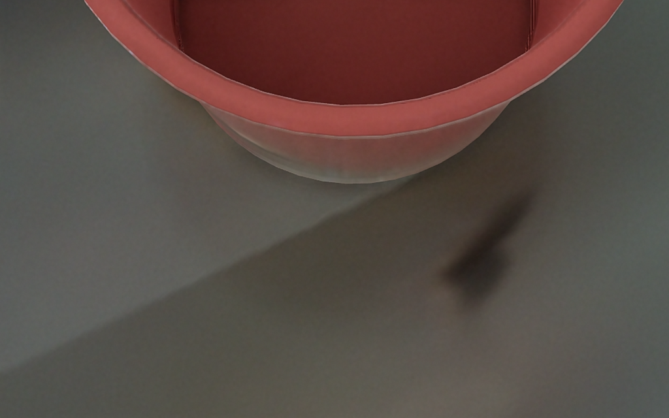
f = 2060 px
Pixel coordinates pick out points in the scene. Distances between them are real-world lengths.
The Euclidean distance from point (x=385, y=176) to point (x=69, y=57) measures 6.8 in.
Seen from the camera, point (x=556, y=311) lies at a depth of 39.3 in.
The distance between the lens and point (x=195, y=127) is 40.1 in.
